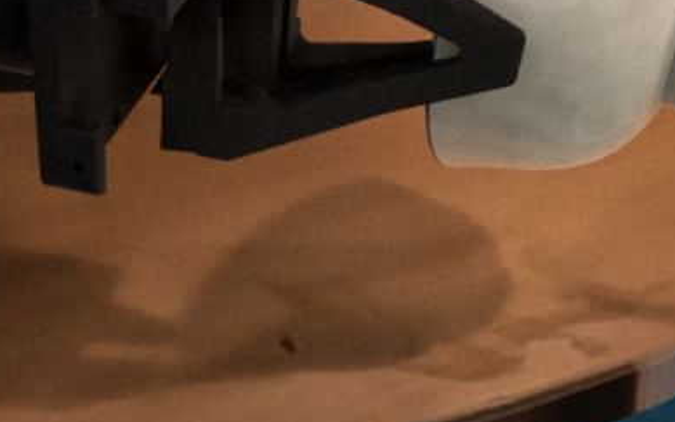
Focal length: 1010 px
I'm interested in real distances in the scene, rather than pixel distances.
A straight line from the spot at (82, 117) to the spot at (243, 110) would be 3.7 centimetres long.
Relative to the camera, the spot at (82, 117) sits at a depth of 23.2 centimetres.
The spot at (235, 49) has a depth from the camera of 24.0 centimetres.
The estimated depth of the spot at (290, 2) from the camera is 25.5 centimetres.
Measured in 3D, the distance from the spot at (235, 49) to the spot at (413, 58) is 4.6 centimetres.
The distance separating the spot at (264, 131) and the spot at (59, 178) is roughly 4.9 centimetres.
In this image, the depth of the spot at (264, 131) is roughly 24.7 centimetres.
The distance from the camera to the spot at (59, 178) is 22.9 centimetres.
